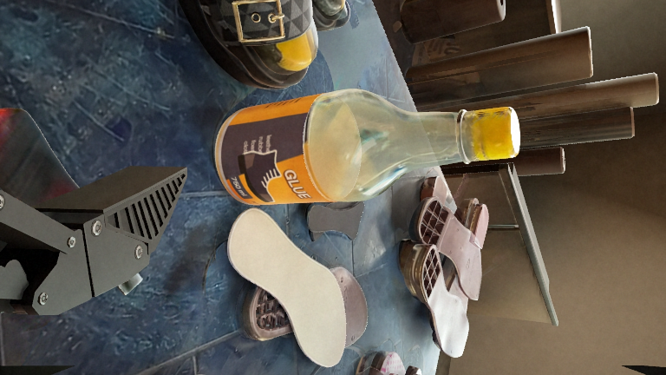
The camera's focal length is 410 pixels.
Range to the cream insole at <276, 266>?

0.404 metres

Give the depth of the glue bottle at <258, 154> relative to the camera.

0.329 metres

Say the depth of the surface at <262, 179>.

0.335 metres

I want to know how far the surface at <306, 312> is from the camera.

0.442 metres

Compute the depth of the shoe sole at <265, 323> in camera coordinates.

0.395 metres

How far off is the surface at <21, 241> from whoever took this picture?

0.103 metres

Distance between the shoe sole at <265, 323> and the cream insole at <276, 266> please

0.054 metres

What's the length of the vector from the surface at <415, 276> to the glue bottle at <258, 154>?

0.359 metres

